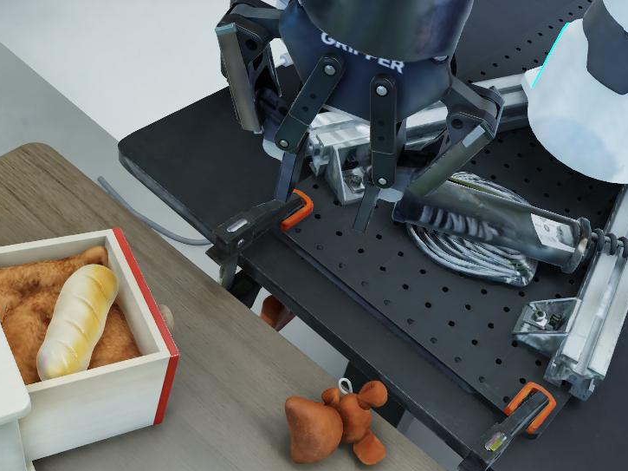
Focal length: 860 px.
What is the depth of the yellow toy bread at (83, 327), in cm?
52.9
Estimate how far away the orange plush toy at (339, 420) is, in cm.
65.5
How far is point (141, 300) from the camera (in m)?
0.570
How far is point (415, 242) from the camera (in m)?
0.758
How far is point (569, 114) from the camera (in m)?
0.781
